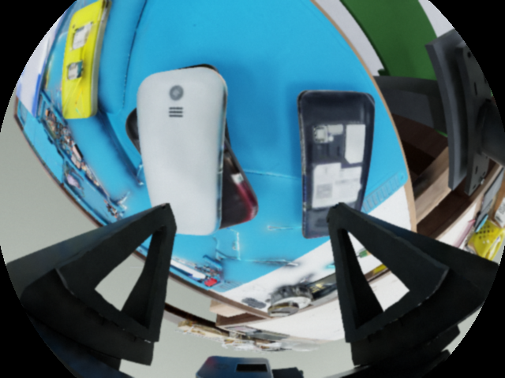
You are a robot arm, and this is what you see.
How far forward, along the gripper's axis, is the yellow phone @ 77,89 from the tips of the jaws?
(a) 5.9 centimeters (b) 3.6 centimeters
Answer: (a) 5.9 centimeters
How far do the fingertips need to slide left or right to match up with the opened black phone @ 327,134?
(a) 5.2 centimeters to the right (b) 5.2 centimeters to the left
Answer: (a) 5.2 centimeters to the right
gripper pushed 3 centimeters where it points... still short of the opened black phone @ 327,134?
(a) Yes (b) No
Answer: (a) Yes
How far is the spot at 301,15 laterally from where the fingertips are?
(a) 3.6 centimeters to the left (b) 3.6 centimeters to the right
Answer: (b) 3.6 centimeters to the right
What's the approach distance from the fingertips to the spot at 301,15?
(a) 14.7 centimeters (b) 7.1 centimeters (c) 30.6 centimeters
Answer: (b) 7.1 centimeters
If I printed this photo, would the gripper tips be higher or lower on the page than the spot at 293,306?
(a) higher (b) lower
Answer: (a) higher
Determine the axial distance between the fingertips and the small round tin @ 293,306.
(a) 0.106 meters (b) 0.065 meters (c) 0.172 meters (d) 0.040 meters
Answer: (d) 0.040 meters
